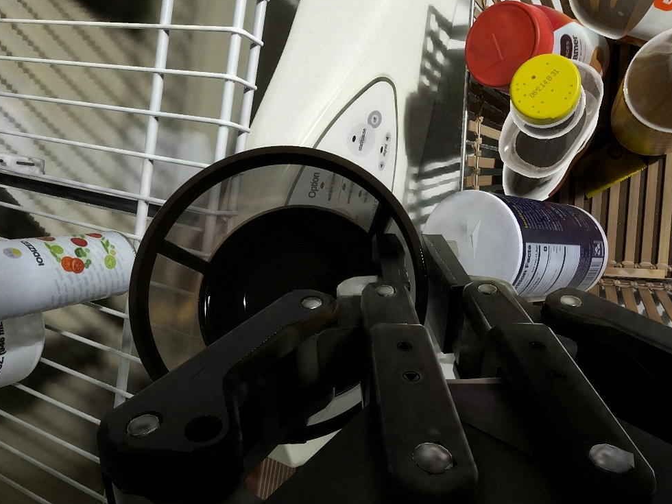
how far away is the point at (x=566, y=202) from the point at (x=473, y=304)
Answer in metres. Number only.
0.421

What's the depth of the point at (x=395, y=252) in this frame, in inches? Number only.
6.0

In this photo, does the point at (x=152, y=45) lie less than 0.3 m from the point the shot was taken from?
no

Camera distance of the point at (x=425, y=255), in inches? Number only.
6.1

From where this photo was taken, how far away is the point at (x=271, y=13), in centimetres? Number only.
86.0

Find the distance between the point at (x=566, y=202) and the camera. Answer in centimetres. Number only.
49.2

